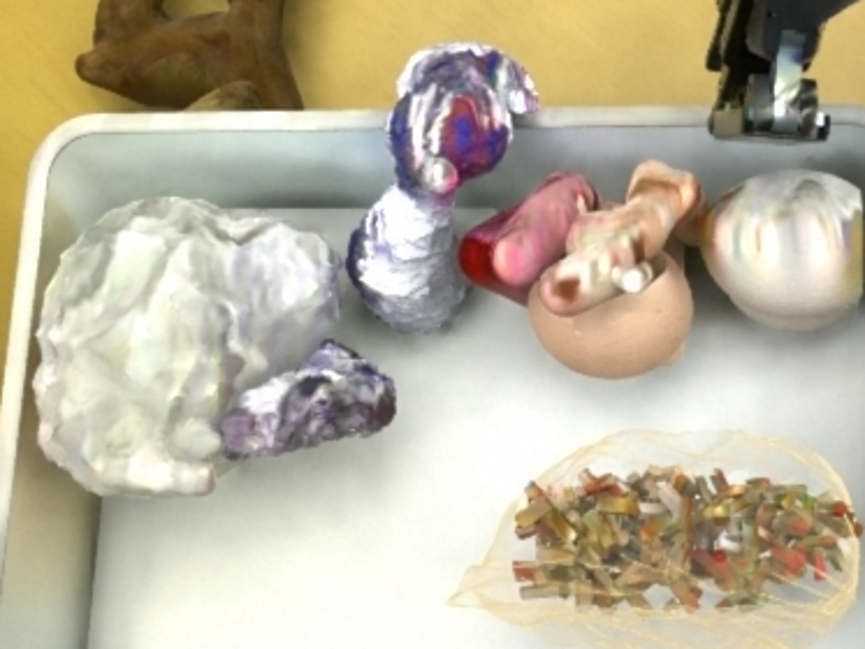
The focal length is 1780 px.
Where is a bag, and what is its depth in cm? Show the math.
Pixel: (573, 562)
Edge pixels: (491, 544), (857, 544)
Span in pixels = 857 - 491 = 366 px
True span ≈ 14.1 cm
Distance = focal length × true span / span in pixels = 1780 × 14.1 / 366 = 68.6 cm
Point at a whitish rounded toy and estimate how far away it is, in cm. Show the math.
Pixel: (780, 235)
Edge pixels: (700, 250), (862, 250)
Span in pixels = 862 - 700 = 162 px
True span ≈ 6.7 cm
Distance = focal length × true span / span in pixels = 1780 × 6.7 / 162 = 73.6 cm
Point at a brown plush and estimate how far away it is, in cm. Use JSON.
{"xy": [207, 61], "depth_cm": 89.2}
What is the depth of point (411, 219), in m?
0.735
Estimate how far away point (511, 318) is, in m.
0.809
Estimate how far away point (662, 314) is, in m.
0.724
